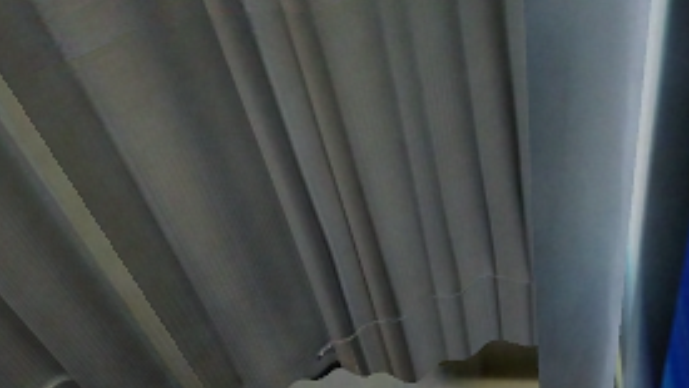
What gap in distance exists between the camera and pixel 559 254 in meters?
0.594

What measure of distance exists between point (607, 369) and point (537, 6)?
0.572 m

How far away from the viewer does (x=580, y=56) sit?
458mm

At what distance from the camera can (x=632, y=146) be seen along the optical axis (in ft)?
1.861

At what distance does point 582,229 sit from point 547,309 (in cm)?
9.5

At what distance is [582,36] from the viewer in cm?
44.7

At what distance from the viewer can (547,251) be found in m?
0.579

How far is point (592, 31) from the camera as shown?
0.451 m

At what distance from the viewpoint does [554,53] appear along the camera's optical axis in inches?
17.35

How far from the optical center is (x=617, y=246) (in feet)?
2.142

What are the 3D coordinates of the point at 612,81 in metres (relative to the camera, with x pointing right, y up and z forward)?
(0.222, 0.095, 0.497)

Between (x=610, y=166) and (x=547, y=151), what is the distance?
0.338ft

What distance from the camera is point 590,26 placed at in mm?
446

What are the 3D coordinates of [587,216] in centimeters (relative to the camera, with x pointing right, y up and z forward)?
(23.2, -1.8, 58.7)

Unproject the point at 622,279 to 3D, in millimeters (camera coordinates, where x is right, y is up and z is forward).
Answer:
(313, -90, 700)
